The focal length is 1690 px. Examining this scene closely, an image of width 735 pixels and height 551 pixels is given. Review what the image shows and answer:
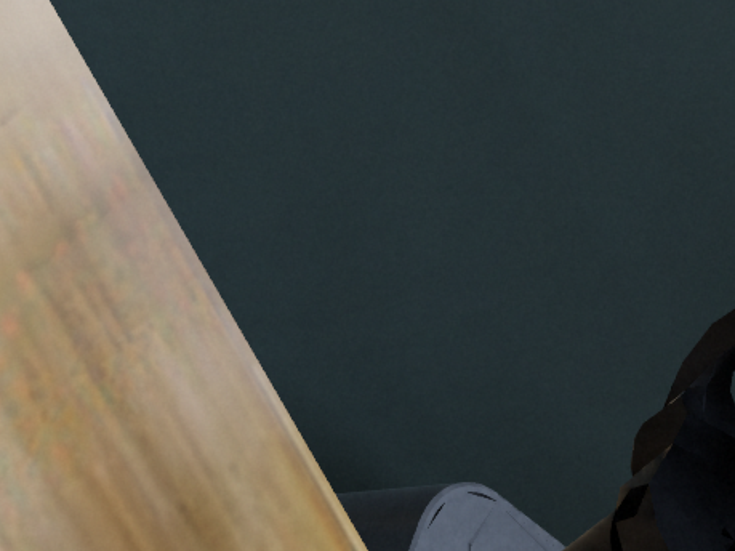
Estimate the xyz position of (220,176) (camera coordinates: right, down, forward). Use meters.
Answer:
(-0.113, -0.076, 1.299)

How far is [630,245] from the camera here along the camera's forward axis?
1604 millimetres

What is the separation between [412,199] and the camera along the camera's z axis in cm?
143.0

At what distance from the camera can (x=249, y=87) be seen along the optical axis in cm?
133.3

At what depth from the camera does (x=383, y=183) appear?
1.411m

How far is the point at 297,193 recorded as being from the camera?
1.348 metres

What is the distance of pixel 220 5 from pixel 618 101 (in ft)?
1.532

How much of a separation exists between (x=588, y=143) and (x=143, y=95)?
495mm

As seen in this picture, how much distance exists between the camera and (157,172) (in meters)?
1.261

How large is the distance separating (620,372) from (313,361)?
0.359 m

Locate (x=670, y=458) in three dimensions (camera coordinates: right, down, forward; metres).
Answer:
(0.053, 0.032, 0.304)

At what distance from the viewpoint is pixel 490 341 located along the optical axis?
1.463m

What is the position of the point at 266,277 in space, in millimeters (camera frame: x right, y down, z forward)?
(-78, 2, 1313)

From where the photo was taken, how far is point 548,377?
1502 mm

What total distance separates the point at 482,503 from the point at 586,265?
1.720 feet

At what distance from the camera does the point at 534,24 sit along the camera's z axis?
156.8cm

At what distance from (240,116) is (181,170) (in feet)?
0.254

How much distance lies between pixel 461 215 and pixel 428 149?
6.4 cm
